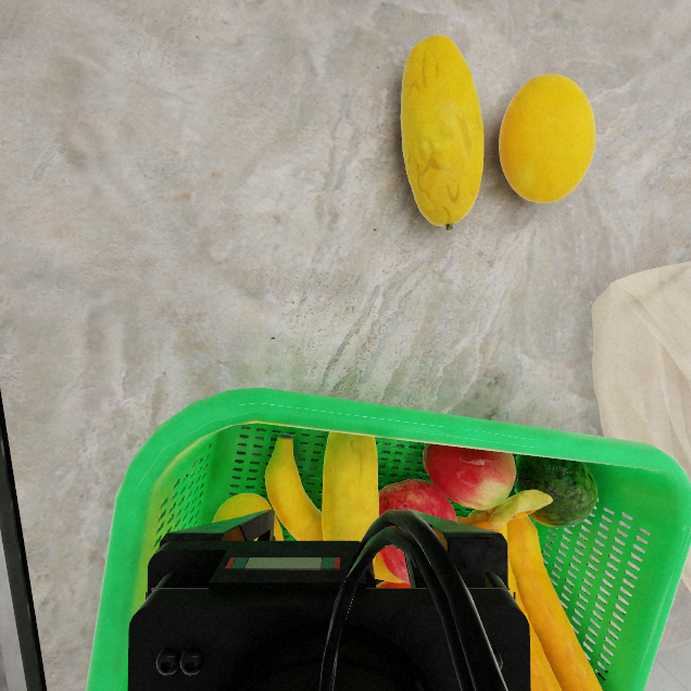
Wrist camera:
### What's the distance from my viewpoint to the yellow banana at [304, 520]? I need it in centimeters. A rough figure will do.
It's 25 cm away.

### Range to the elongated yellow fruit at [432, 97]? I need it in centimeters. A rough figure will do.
The elongated yellow fruit at [432, 97] sits about 21 cm away.

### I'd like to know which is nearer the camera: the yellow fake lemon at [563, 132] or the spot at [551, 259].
It looks like the yellow fake lemon at [563, 132] is nearer.

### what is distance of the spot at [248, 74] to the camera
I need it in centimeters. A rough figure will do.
About 22 cm.

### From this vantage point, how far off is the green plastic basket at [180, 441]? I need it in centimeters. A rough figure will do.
Its depth is about 15 cm.

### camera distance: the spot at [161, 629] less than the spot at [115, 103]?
yes

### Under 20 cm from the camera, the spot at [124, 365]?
no

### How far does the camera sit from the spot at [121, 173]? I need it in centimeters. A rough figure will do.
Close to 22 cm.

